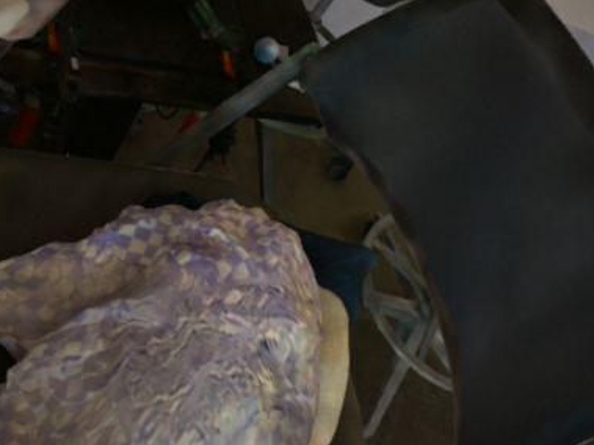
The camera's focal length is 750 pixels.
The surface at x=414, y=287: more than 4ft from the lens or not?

Yes

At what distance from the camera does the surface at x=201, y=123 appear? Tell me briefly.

The surface at x=201, y=123 appears at a camera distance of 3.0ft.

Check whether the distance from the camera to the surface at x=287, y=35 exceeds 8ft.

No

